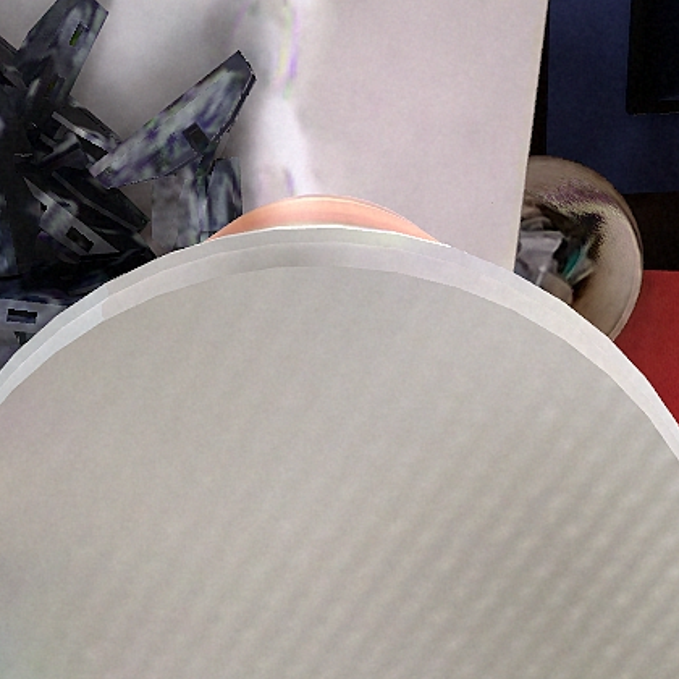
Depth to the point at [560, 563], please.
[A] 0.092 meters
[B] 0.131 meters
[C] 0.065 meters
C
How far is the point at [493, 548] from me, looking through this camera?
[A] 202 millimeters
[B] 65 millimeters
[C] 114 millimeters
B
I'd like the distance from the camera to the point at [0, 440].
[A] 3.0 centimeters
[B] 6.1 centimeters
B
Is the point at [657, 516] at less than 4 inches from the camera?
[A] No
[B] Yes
B
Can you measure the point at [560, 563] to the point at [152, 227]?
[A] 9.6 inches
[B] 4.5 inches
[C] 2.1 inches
A
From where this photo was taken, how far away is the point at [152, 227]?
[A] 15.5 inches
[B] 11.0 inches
B
